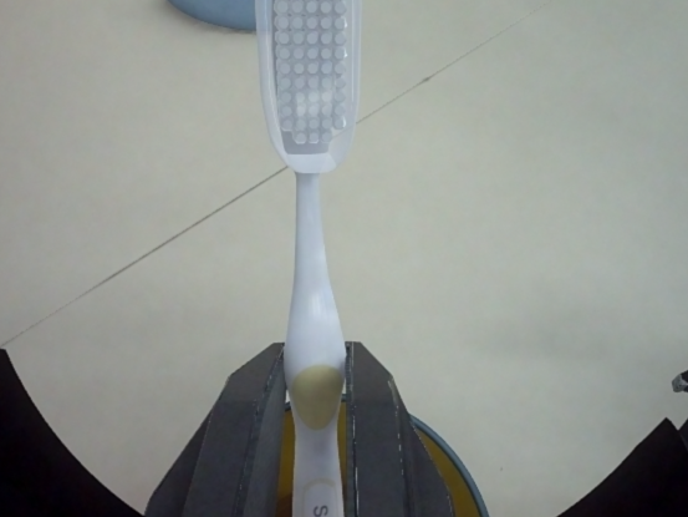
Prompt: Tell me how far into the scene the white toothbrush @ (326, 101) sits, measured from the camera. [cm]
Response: 7.8cm.

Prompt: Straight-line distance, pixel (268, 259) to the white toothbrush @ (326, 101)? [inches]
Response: 8.8in.

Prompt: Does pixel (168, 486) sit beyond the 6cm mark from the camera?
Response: Yes.

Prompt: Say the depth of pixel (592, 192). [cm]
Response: 34.6cm.

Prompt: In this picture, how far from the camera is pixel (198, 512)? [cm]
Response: 6.8cm.

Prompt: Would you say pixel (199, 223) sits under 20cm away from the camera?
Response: No.

